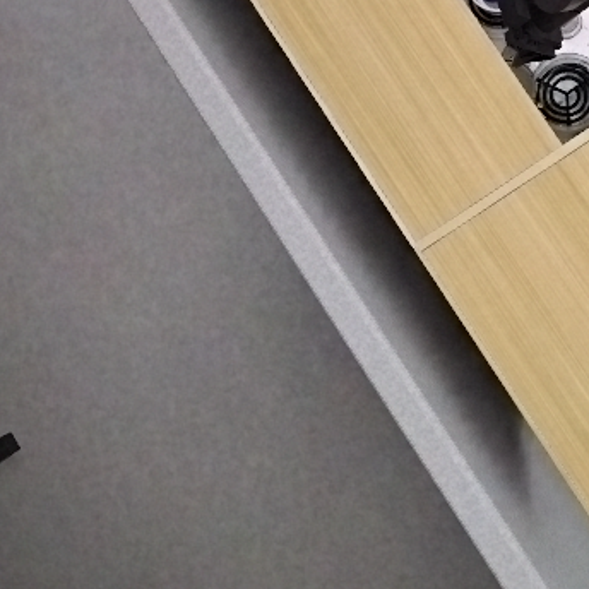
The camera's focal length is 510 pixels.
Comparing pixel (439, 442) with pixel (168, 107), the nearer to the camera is pixel (439, 442).
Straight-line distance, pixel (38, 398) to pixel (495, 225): 6.6 feet.
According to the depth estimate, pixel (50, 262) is 6.6 feet from the camera.
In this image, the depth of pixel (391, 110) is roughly 1.4 feet.
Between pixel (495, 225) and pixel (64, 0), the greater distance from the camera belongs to pixel (64, 0).
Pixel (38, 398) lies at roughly 7.0 feet from the camera.
